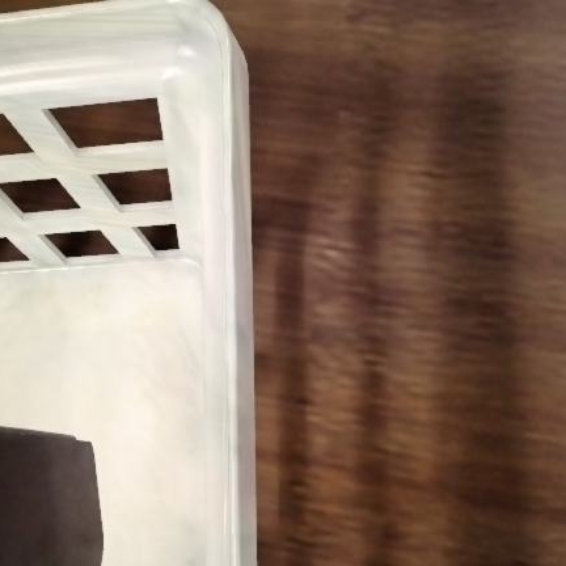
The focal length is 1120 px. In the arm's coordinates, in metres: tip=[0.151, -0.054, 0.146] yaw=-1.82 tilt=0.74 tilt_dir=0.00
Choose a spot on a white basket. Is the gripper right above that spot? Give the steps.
White basket: at (39, 341)
Spot straight below the gripper: (444, 463)
Gap right in the picture ~ -0.071 m
Gap up in the picture ~ 0.021 m
Picture right, in the arm's axes = (cos(yaw), sin(yaw)) = (cos(-1.82), sin(-1.82)) = (-0.247, -0.969)
Picture up, in the arm's axes = (-sin(yaw), cos(yaw)) = (0.969, -0.247)
Move = gap right * picture right + gap up * picture up = -0.071 * (-0.247, -0.969) + 0.021 * (0.969, -0.247) = (0.038, 0.064) m
Goal = tip + move = (0.151, -0.054) + (0.038, 0.064) = (0.189, 0.010) m
Length of the move = sqrt(0.038**2 + 0.064**2) = 0.074 m
Lined up (within 0.02 m)? 0.074 >= 0.02, so no
